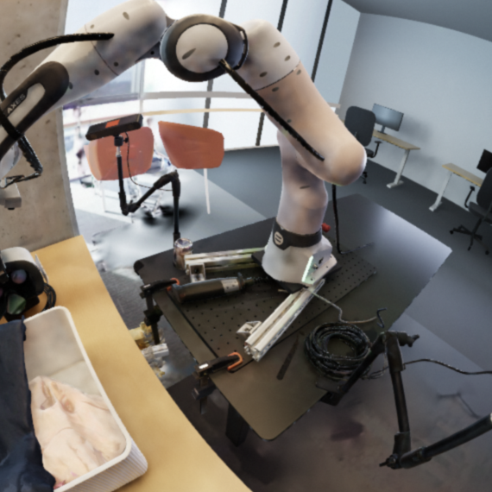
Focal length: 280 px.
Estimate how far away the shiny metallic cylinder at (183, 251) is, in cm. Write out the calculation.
Physical size ≈ 8.9 cm
Edge pixels: (182, 270), (184, 238)
Size in pixels = √((184 - 182)² + (270 - 238)²) = 32 px
Distance = focal length × physical size / size in pixels = 280 × 8.9 / 32 = 77.9 cm
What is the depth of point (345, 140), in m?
0.475
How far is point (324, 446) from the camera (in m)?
1.087
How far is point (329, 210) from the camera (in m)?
1.245
